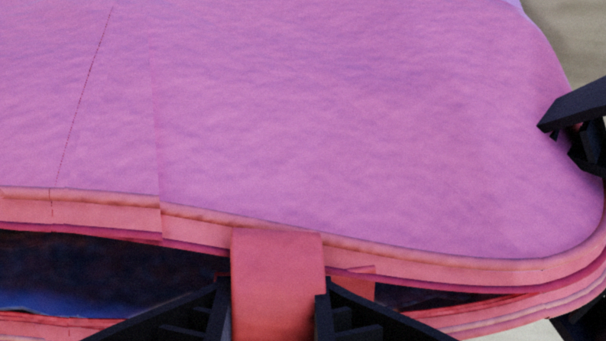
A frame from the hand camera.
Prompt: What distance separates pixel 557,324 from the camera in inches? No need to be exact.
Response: The estimated depth of pixel 557,324 from the camera is 6 inches.

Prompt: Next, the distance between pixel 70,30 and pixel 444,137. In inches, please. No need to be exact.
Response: The segment joining pixel 70,30 and pixel 444,137 has a length of 3 inches.

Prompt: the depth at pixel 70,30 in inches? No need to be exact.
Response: Pixel 70,30 lies at roughly 6 inches from the camera.

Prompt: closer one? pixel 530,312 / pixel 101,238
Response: Weighing pixel 530,312 against pixel 101,238 for camera distance, the nearer is pixel 530,312.

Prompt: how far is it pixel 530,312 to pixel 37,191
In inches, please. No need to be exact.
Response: A string stretched from pixel 530,312 to pixel 37,191 would measure 3 inches.

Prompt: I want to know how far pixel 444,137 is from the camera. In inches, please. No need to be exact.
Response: From the lens, pixel 444,137 is about 5 inches away.

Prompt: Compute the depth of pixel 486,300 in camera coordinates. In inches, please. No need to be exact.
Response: Pixel 486,300 has a depth from the camera of 5 inches.

